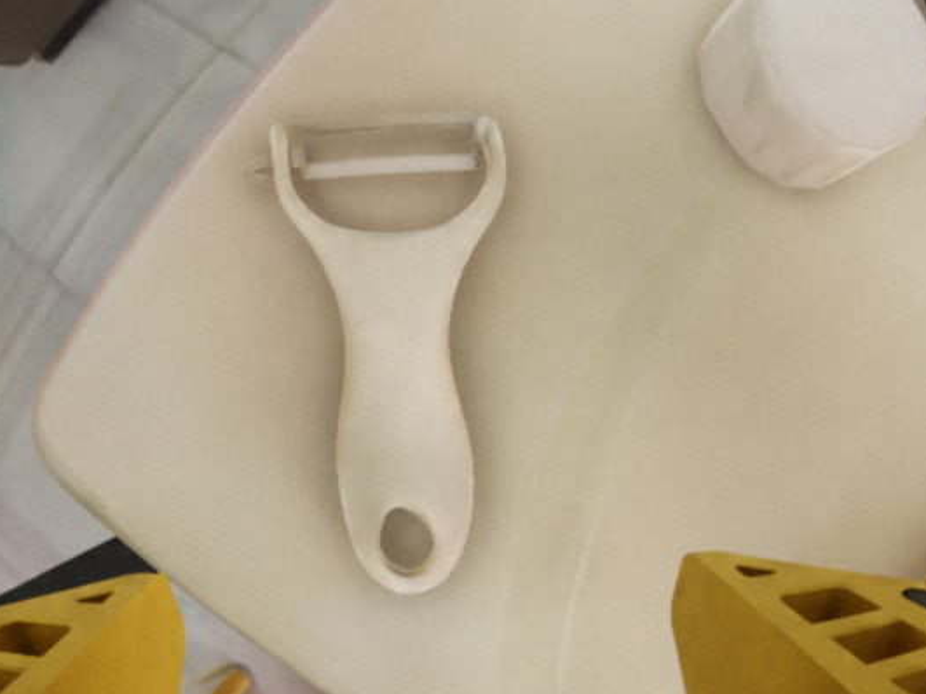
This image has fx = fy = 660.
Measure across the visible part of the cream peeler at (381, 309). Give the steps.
Actual size ≈ 12.3 cm
Endpoints: (369, 117), (401, 592)
Size in pixels = sqrt((401 - 369)^2 + (592 - 117)^2) = 476 px
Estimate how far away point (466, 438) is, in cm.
15.4
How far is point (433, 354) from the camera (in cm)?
15.0
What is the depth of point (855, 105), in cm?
13.2
